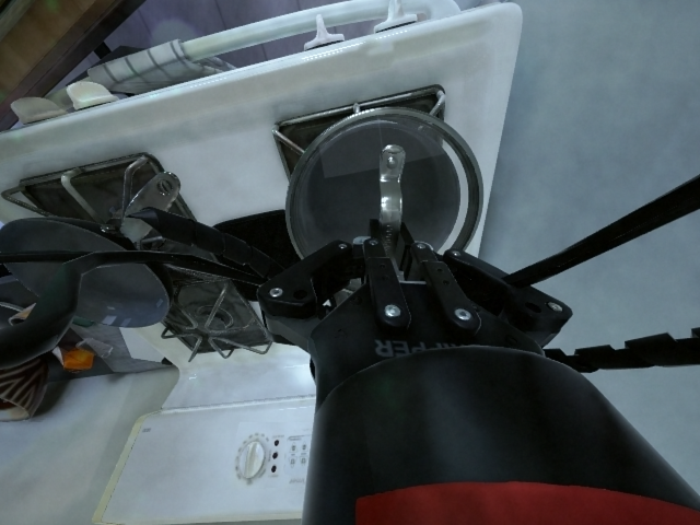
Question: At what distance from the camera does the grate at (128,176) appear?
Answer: 27.3 cm.

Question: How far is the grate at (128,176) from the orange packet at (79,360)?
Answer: 97.6 cm.

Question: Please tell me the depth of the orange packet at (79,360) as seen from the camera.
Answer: 77.1 cm.

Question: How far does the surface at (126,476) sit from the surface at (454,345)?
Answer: 69.6 cm.

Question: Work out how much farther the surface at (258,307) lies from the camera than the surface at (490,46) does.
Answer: 24.2 cm.

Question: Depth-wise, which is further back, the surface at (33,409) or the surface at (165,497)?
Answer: The surface at (33,409).

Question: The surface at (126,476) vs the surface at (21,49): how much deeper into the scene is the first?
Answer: 10.2 cm.

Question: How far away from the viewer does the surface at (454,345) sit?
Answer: 7.2 cm.

